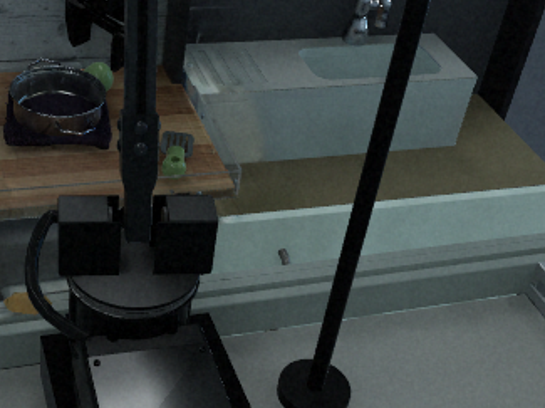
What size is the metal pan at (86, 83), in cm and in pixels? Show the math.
Actual size: about 9.7 cm
Edges: (10, 85), (100, 115)
Size in the image = sqrt((100 - 10)^2 + (115 - 85)^2) = 95 px
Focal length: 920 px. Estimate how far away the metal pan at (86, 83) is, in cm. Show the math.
Depth = focal length * actual size / size in the image = 920 * 9.7 / 95 = 93.9 cm
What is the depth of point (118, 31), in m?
0.937
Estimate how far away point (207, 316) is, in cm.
76.1
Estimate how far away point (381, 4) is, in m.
1.046
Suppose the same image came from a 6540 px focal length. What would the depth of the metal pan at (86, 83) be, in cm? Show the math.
Depth = focal length * actual size / size in the image = 6540 * 9.7 / 95 = 667.8 cm
